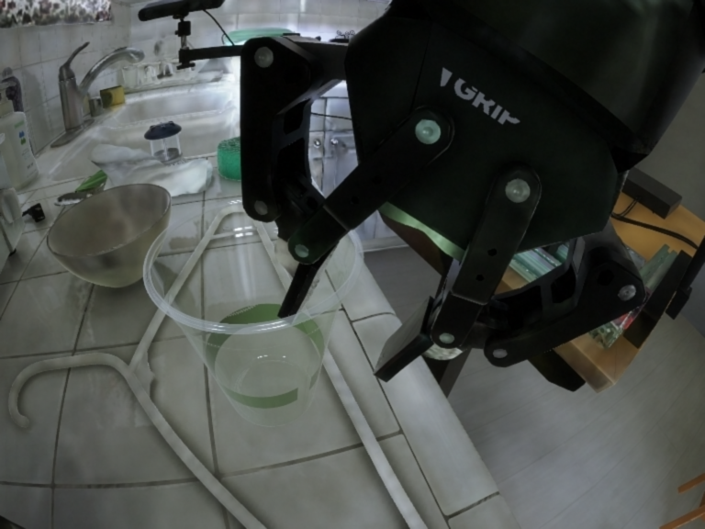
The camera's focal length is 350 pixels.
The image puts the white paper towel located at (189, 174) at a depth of 39.2 cm.
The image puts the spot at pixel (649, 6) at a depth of 2.9 cm.
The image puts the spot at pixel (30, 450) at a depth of 13.3 cm.
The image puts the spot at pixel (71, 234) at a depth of 25.4 cm.
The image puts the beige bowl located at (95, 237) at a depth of 28.0 cm.
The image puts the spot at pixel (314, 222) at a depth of 10.4 cm.
